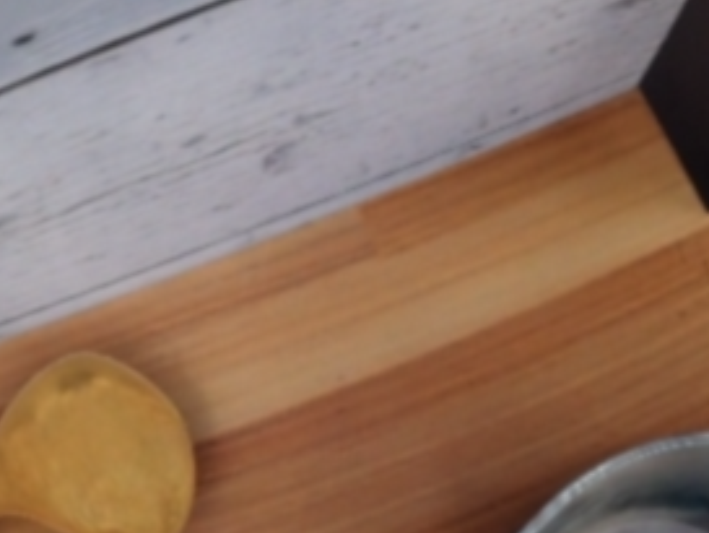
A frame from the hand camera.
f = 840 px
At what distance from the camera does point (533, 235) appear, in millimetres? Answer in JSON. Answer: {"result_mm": 243}
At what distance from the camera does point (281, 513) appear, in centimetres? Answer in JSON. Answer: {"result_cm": 22.2}
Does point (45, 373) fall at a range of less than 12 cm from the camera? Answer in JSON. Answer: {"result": false}
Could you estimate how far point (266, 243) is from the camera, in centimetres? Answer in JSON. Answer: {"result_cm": 24.3}
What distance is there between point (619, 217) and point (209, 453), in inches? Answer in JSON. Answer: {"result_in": 5.4}
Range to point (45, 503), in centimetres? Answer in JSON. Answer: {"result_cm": 19.5}
